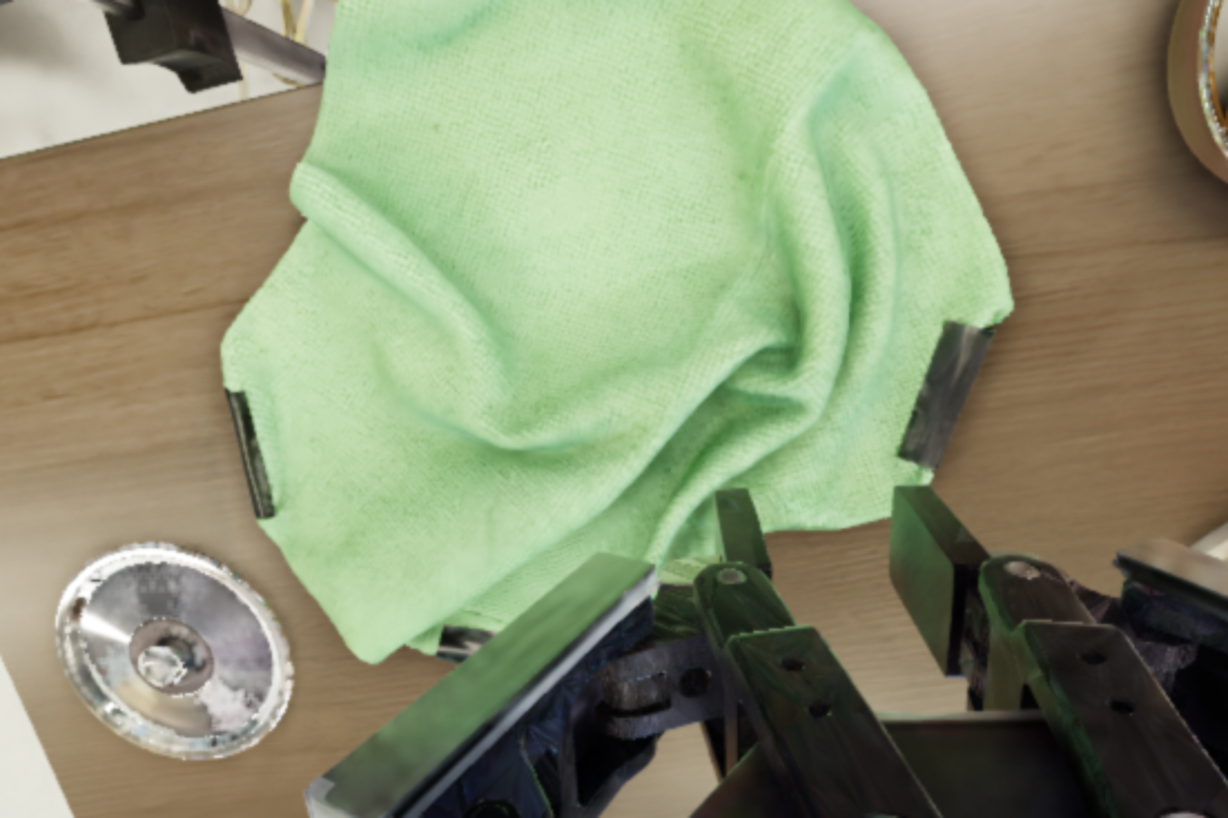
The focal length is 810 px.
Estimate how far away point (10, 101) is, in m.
0.958
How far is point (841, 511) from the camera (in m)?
0.280
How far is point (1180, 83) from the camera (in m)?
0.229
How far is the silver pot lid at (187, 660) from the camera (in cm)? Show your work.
Real span: about 9.8 cm
Endpoints: (69, 581), (278, 720)
Apparent span = sqrt((278 - 69)^2 + (720 - 581)^2) = 251 px
Distance from the camera = focal length * real span / apparent span = 810 * 9.8 / 251 = 31.6 cm
